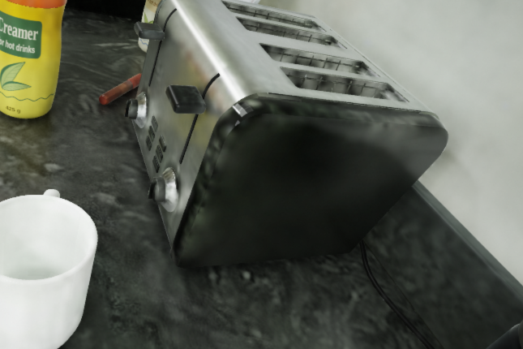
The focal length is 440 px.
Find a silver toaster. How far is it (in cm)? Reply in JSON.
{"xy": [258, 96], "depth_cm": 33.2}
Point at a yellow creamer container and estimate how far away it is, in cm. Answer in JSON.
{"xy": [19, 45], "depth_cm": 45.8}
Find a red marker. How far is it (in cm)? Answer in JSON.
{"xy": [128, 85], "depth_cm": 63.3}
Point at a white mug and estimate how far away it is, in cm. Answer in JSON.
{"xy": [56, 246], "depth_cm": 33.7}
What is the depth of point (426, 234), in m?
0.448
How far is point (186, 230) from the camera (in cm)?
37.9
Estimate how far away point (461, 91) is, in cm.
43.9
